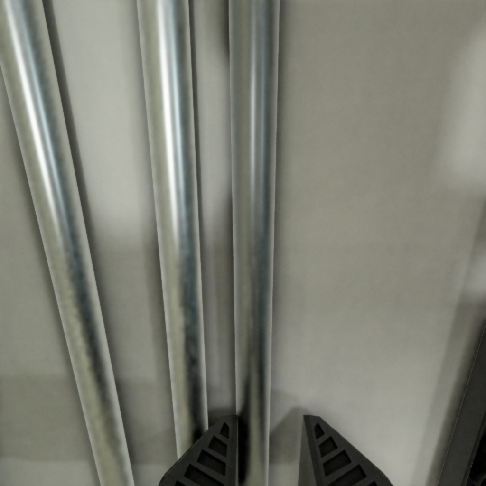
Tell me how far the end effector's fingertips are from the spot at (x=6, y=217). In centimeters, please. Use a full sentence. Measured at the fingertips, my distance to the spot at (x=6, y=217) is 9.0 centimeters.
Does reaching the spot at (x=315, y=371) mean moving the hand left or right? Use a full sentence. Relative to the end effector, the spot at (x=315, y=371) falls on the right.
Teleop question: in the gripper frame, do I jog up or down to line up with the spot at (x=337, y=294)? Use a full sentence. To aim directly at the spot at (x=337, y=294), the end effector must shift, in its own frame, up.
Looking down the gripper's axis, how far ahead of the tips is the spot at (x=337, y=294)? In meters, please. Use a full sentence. Projected onto the approach axis, the distance from the fingertips to the spot at (x=337, y=294) comes to 0.007 meters.
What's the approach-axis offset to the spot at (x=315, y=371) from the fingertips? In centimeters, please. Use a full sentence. Moving straight along its axis, the tool tip reaches the level of the spot at (x=315, y=371) after 0.7 centimeters.
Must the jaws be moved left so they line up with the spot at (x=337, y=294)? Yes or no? No.
